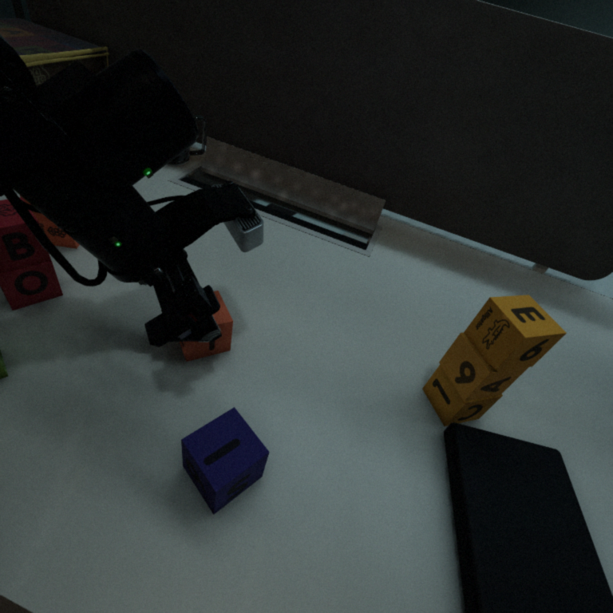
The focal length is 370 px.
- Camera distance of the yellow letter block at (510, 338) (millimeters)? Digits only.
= 319
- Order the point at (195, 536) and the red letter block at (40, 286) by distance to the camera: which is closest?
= point at (195, 536)
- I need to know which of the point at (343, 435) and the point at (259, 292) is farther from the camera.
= point at (259, 292)
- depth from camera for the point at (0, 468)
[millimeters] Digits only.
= 290
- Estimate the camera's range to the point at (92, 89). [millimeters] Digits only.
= 210
